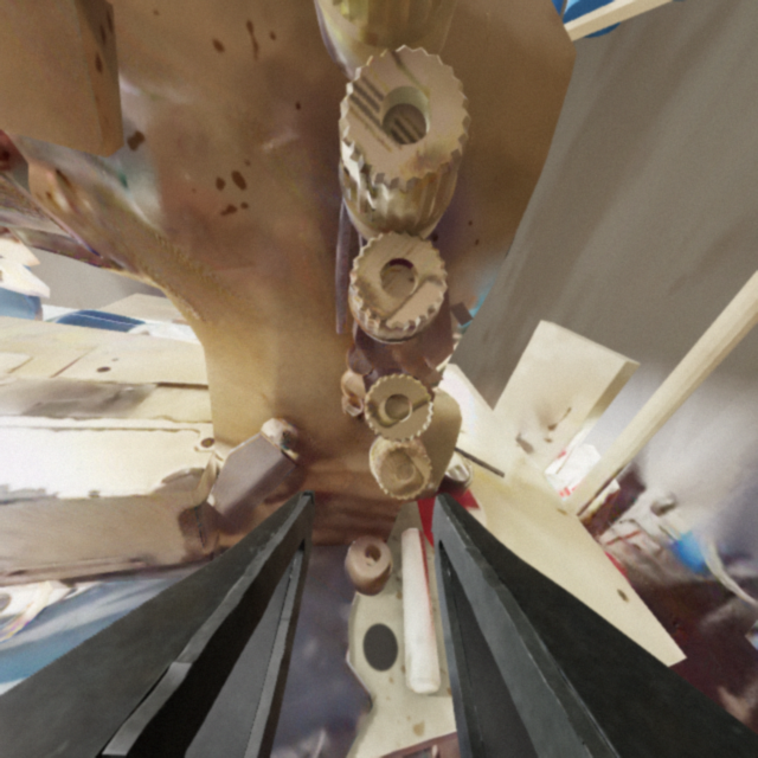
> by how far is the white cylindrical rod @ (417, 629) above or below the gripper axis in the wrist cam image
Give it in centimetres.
Down by 15.9 cm
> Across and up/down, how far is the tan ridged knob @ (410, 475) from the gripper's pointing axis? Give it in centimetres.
Right by 1.6 cm / down by 1.2 cm
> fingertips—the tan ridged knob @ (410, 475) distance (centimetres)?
3.7 cm
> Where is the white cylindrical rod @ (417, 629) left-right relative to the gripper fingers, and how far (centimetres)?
Right by 2.8 cm
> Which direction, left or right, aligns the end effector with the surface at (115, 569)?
Left
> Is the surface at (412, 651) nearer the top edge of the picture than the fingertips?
No
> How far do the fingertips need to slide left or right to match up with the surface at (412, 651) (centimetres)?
Right by 2.4 cm
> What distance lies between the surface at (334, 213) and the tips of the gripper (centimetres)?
10.7 cm
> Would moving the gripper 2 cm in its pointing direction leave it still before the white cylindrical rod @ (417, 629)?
Yes
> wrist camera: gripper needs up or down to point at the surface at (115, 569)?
Down
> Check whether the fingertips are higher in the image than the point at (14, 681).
Yes
